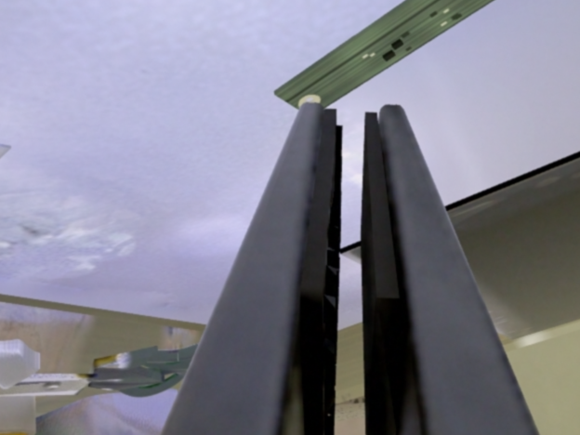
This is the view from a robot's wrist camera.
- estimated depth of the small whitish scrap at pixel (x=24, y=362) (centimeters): 22.6
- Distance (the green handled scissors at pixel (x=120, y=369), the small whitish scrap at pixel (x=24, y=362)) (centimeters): 4.7
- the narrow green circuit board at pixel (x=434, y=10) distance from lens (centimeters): 9.6
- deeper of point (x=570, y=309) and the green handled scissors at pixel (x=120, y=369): point (x=570, y=309)
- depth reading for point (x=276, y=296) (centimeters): 4.4
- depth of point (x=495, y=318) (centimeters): 39.0
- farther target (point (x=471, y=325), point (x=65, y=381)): point (x=65, y=381)
